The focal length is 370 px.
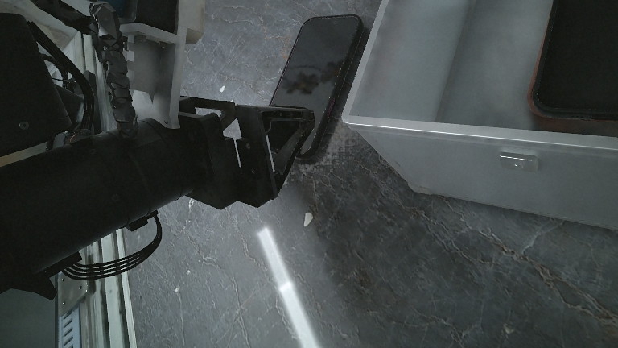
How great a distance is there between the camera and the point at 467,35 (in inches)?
11.45

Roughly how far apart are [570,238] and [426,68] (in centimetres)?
13.5

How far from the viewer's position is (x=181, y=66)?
0.234 metres

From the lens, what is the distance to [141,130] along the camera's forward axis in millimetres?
232

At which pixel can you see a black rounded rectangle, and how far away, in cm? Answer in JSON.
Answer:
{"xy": [348, 55], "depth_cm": 34.3}

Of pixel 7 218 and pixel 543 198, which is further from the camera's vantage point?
pixel 543 198

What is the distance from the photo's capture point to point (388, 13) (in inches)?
7.73

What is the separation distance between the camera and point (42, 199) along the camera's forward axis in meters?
0.185

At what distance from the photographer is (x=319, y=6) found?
407mm

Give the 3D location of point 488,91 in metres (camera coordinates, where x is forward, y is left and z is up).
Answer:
(0.266, -0.129, 0.060)

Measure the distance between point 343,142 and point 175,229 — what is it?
216 millimetres

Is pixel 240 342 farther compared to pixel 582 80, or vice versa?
pixel 240 342

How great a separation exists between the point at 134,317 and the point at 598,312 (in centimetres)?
40.2

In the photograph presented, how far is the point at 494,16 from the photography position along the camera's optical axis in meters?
0.284

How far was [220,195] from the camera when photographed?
242mm

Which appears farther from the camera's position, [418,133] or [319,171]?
[319,171]

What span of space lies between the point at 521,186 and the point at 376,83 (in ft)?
0.300

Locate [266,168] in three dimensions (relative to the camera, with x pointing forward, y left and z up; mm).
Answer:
(245, 28, 3)
